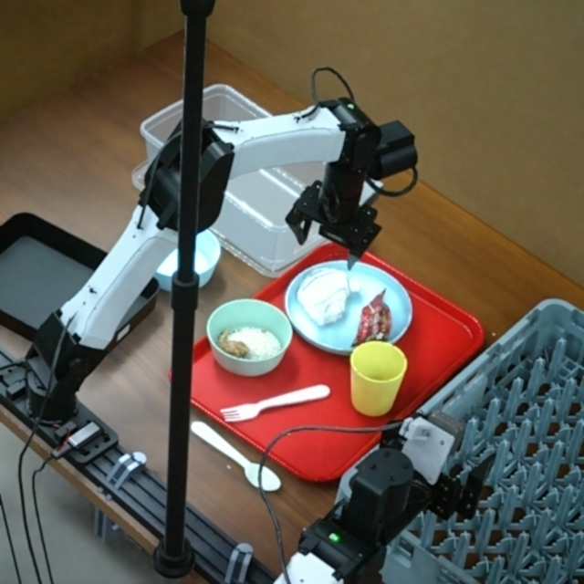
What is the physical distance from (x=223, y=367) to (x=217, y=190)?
0.37 metres

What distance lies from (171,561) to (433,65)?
0.91 m

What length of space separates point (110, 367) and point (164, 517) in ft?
0.95

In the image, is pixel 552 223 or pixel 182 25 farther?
pixel 182 25

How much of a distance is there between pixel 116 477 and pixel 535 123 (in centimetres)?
80.9

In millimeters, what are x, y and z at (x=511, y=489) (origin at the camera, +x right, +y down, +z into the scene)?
(280, 252, 2157)

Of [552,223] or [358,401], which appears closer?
[358,401]

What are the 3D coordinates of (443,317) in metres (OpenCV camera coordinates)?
(0.223, 0.037, 2.494)

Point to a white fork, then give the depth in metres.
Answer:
[299,396], 2.349 metres

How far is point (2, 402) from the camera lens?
2.31 metres

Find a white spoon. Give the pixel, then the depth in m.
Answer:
(254, 474), 2.252 m

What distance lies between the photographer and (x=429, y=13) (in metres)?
2.52

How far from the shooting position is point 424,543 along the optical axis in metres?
2.16

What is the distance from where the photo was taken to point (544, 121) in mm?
2462

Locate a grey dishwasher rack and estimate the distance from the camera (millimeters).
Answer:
[541,326], 2415 millimeters

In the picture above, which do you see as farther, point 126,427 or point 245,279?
point 245,279

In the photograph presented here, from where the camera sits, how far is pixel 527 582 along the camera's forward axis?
2.15 meters

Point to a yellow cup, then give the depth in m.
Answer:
[380,387], 2.285 m

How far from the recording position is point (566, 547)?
217.8cm

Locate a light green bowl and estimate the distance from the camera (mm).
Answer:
(233, 312), 2420 mm

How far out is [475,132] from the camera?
2.58 metres

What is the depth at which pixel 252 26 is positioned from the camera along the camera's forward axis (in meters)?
2.84
